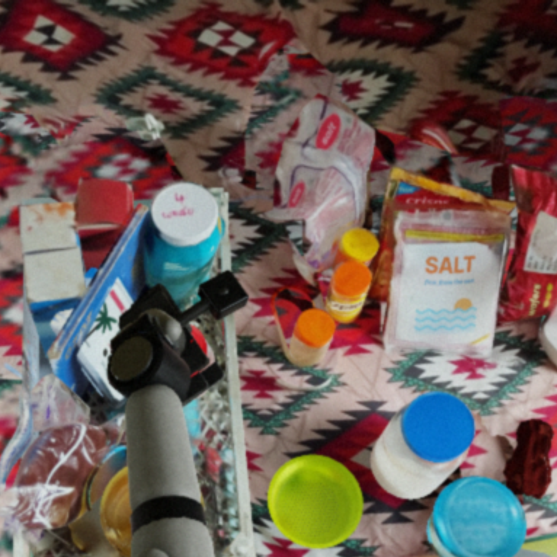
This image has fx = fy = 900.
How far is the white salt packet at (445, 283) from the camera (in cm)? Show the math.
Real span ≈ 19.3 cm
Edges: (439, 353), (453, 208)
Span in the image = √((453 − 439)² + (353 − 208)²) = 146 px
Depth = focal length × real span ÷ span in the image = 900 × 19.3 ÷ 146 = 119.0 cm
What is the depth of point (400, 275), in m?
1.198
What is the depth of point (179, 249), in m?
1.129
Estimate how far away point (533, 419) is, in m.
1.157
